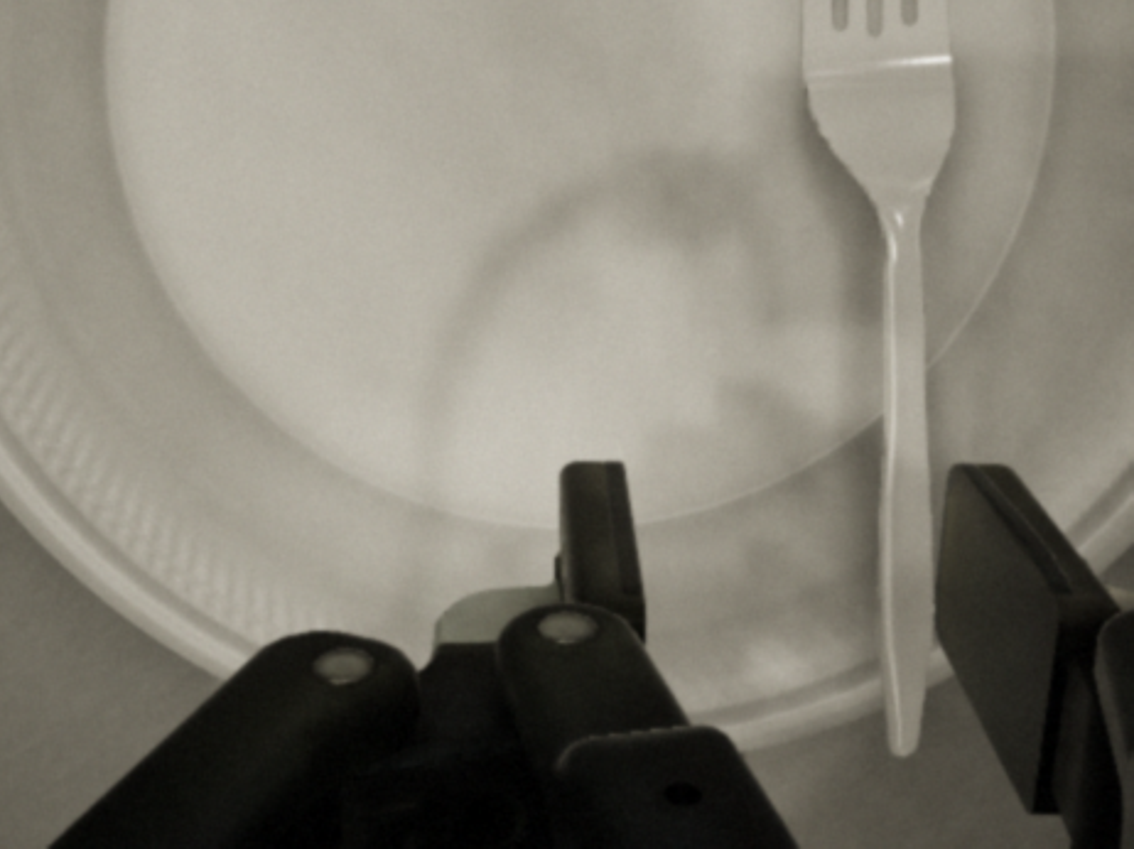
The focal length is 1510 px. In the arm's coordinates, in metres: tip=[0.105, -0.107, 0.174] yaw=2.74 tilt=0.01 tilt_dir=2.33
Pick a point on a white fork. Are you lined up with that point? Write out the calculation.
White fork: pixel (887, 82)
Going straight down, the gripper lands at: (694, 305)
Error right in the picture: about 0.028 m
Error up in the picture: about 0.038 m
Picture right, in the arm's axes = (cos(yaw), sin(yaw)) = (cos(2.74), sin(2.74)) = (-0.920, 0.391)
Picture up, in the arm's axes = (-sin(yaw), cos(yaw)) = (-0.391, -0.920)
Move = error right * picture right + error up * picture up = 0.028 * (-0.920, 0.391) + 0.038 * (-0.391, -0.920) = (-0.041, -0.024) m
New position = tip + move = (0.105, -0.107) + (-0.041, -0.024) = (0.064, -0.131) m
Length of the move = sqrt((-0.041)^2 + (-0.024)^2) = 0.048 m
Lined up (within 0.02 m)? 0.048 >= 0.02, so no
